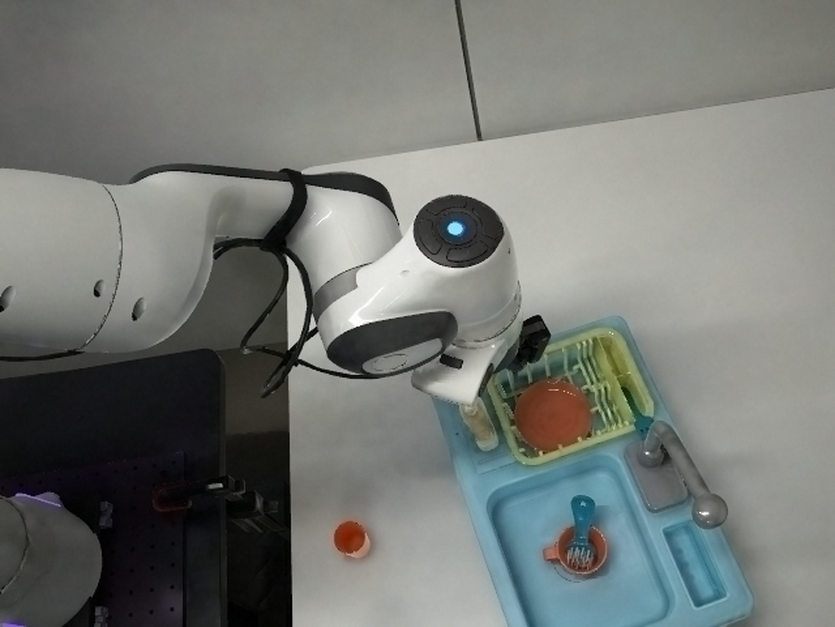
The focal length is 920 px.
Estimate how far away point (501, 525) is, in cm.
114.5
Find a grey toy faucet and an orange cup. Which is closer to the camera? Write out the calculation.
Grey toy faucet: at (652, 455), depth ≈ 104.4 cm
Orange cup: at (358, 541), depth ≈ 120.4 cm
Depths: 104.4 < 120.4
Answer: grey toy faucet
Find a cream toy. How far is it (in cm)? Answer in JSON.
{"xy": [485, 443], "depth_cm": 108.6}
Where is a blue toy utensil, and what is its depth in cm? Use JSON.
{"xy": [574, 551], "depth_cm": 109.8}
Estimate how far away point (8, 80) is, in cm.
124.4
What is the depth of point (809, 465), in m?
1.162
